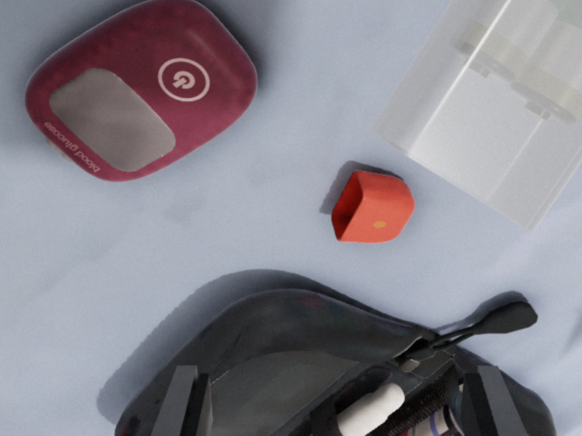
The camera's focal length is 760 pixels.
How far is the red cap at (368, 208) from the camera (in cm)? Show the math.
Actual span ≈ 3.0 cm
Endpoints: (335, 203), (411, 216)
Span in pixels = √((411 - 335)² + (216 - 203)²) = 77 px
Distance = focal length · actual span / span in pixels = 760 · 3.0 / 77 = 29.6 cm
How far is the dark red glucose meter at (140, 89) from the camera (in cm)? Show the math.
Actual span ≈ 5.4 cm
Endpoints: (98, 23), (183, 157)
Span in pixels = √((183 - 98)² + (157 - 23)²) = 159 px
Distance = focal length · actual span / span in pixels = 760 · 5.4 / 159 = 25.8 cm
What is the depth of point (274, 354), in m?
0.35
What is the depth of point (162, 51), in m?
0.24
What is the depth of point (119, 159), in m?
0.27
